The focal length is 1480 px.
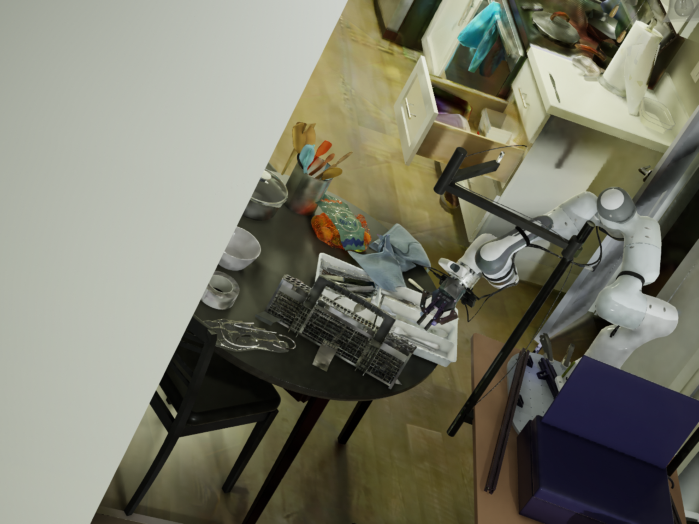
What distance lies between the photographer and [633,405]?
4.105 metres

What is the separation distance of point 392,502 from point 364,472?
151 mm

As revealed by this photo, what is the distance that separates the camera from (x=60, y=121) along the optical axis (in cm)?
302.9

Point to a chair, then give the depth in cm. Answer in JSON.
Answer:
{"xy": [218, 404], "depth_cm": 453.7}

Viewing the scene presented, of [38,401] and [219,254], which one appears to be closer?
[219,254]

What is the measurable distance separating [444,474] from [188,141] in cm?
268.4

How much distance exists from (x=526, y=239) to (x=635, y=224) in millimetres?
325

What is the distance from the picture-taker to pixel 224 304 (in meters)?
4.427

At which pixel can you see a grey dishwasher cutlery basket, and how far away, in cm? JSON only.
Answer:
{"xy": [371, 352], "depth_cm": 445.1}

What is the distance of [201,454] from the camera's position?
197.08 inches

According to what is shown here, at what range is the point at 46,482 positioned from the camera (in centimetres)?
369.5

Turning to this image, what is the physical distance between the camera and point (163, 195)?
10.396 feet

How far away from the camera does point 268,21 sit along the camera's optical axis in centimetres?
292.2

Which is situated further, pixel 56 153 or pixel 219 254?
pixel 219 254

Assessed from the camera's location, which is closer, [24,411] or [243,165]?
[243,165]

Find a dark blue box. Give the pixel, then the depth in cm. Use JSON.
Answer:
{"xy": [639, 433], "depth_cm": 415.4}

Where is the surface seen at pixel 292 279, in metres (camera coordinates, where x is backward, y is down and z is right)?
(-4.491, 0.054, -0.173)

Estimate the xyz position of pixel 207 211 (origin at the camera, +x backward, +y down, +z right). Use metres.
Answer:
(-3.205, -0.109, -0.307)

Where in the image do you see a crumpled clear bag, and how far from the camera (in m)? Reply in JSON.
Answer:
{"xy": [225, 331], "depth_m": 4.315}

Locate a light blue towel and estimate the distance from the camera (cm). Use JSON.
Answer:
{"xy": [394, 254], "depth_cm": 499.4}

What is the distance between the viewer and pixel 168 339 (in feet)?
11.252

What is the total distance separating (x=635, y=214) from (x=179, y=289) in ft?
5.385
